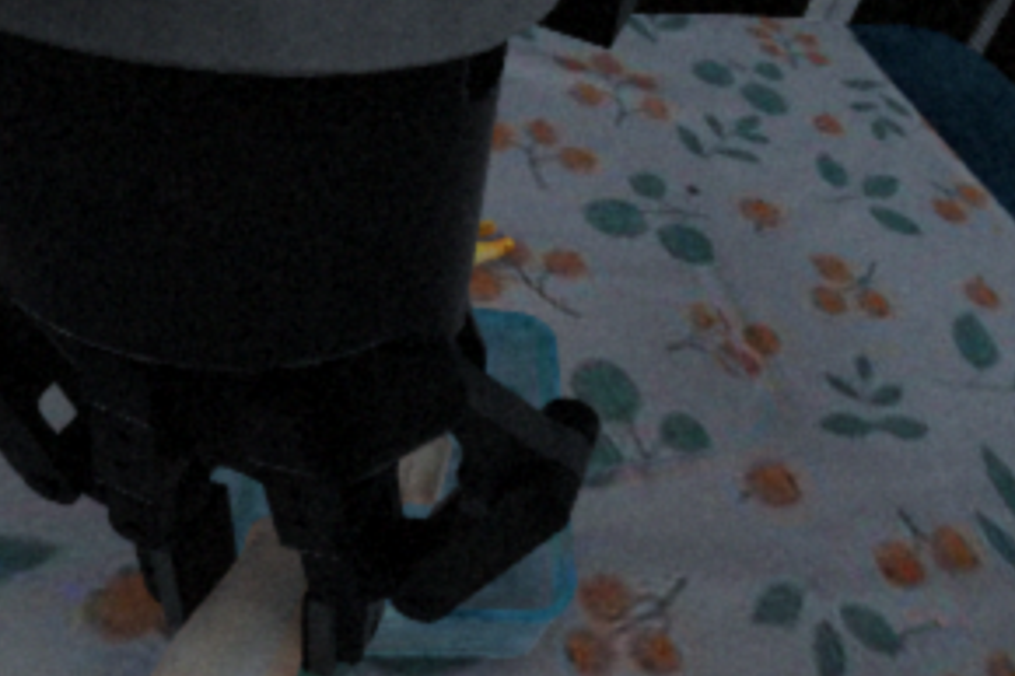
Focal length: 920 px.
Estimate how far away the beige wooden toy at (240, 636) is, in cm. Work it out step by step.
Real size ≈ 2.7 cm
Opposite edges: (199, 609), (297, 674)
Size in pixels = √((297 − 199)² + (674 − 609)²) = 118 px
Depth = focal length × real size ÷ size in pixels = 920 × 2.7 ÷ 118 = 21.1 cm
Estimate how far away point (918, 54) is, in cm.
73.9
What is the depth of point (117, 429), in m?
0.17
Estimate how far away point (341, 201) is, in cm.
11.2
